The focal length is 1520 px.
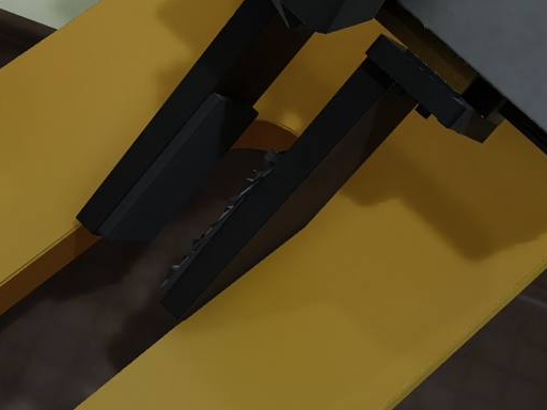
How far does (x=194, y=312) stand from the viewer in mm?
373

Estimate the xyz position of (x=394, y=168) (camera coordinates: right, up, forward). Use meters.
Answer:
(0.032, 0.010, 0.397)

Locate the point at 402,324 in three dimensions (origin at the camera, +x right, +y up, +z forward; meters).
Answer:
(0.032, -0.030, 0.376)

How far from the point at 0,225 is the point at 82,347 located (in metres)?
0.053

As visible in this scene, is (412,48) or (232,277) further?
(232,277)

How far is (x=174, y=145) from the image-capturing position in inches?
14.58

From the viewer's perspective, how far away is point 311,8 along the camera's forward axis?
32.3 cm

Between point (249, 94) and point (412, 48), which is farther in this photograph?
point (249, 94)

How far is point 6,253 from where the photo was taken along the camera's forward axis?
377mm

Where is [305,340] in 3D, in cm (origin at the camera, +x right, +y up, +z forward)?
(0.8, -3.3, 37.1)

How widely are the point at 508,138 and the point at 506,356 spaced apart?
0.070 m

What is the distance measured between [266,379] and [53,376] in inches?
2.92

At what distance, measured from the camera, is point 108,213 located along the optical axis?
375 millimetres

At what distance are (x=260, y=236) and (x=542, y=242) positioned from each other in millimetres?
77

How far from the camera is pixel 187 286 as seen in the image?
0.366 m

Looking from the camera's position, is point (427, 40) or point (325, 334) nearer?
point (427, 40)

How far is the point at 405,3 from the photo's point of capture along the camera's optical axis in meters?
0.344

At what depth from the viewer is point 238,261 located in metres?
0.367

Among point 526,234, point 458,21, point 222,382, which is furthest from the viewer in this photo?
point 526,234

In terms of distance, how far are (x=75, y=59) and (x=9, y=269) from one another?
6.4cm

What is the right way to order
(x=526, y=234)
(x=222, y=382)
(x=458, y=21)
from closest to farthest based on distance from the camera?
(x=458, y=21) → (x=222, y=382) → (x=526, y=234)

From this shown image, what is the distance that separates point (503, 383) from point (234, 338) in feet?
0.324

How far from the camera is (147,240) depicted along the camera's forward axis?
398 mm
